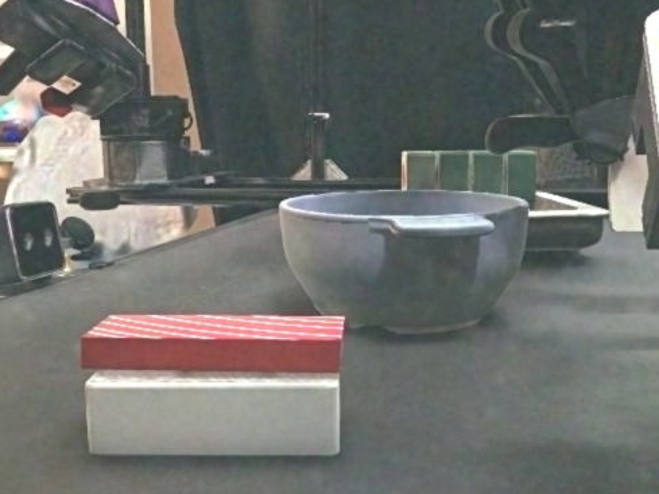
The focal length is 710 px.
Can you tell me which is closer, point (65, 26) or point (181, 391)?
point (181, 391)

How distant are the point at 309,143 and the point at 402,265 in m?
0.699

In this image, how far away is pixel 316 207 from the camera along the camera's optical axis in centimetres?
38.5

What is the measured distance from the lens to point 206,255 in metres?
0.518

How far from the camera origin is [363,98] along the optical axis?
96.1 centimetres

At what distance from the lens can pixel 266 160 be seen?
1048 mm

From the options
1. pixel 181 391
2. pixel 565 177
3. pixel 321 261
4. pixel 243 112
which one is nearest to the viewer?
pixel 181 391

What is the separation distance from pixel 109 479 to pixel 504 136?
220mm

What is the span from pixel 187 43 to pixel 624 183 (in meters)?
0.928

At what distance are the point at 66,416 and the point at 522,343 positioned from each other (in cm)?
18.1

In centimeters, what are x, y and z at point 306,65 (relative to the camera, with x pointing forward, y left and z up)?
(95.7, 3.1, 24.7)

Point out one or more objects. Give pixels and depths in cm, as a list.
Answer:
- blue-grey bowl (330,251): 30.5 cm

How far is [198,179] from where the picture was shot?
2.985ft

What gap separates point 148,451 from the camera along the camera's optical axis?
0.658 feet

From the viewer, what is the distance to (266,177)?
104.9 centimetres

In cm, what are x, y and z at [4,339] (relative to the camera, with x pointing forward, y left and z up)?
(31.6, 14.5, -4.2)

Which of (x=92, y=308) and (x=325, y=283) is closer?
(x=325, y=283)

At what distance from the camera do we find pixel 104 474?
7.59 inches
